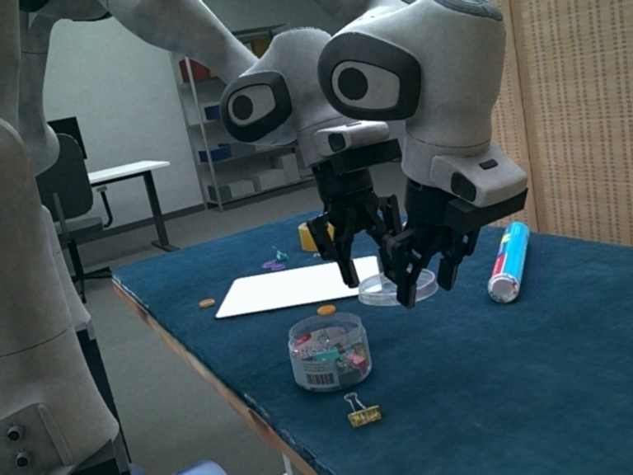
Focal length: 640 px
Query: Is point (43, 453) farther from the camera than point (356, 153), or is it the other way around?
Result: I'd go with point (356, 153).
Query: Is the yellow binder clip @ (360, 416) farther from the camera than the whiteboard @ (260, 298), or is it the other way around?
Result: I'd go with the whiteboard.
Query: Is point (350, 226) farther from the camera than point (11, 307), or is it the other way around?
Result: I'd go with point (350, 226).
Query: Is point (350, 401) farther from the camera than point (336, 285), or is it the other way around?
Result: I'd go with point (336, 285).
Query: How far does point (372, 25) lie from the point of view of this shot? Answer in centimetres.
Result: Somewhere near 60.6 centimeters.
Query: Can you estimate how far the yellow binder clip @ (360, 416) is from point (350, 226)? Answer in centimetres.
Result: I'd say 25.1 centimeters.
